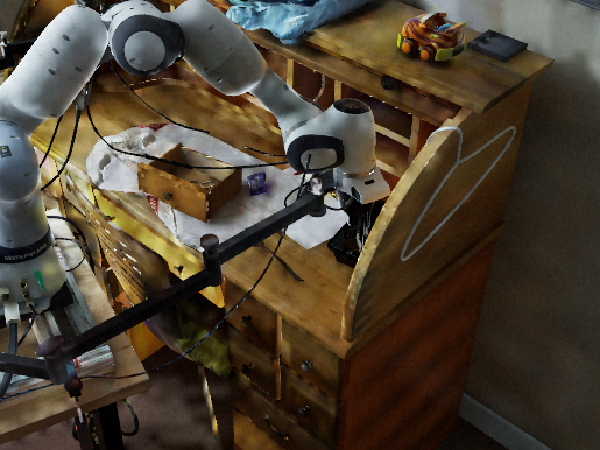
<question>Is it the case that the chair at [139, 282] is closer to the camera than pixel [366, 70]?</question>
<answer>no</answer>
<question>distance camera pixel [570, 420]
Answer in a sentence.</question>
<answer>Relative to the camera, pixel [570, 420] sits at a depth of 222 centimeters.</answer>
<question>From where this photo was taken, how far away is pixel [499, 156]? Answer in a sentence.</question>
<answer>The estimated depth of pixel [499, 156] from the camera is 181 centimeters.</answer>
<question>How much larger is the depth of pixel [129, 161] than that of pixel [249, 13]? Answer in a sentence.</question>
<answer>Pixel [129, 161] is more remote from the camera than pixel [249, 13] by 31 centimeters.</answer>
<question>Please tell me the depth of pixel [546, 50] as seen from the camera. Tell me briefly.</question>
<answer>The depth at pixel [546, 50] is 178 centimeters.</answer>
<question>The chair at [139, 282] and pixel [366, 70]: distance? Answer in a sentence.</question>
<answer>The direct distance between the chair at [139, 282] and pixel [366, 70] works out to 75 centimeters.</answer>
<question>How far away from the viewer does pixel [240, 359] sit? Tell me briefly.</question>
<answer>Pixel [240, 359] sits 204 centimeters from the camera.</answer>
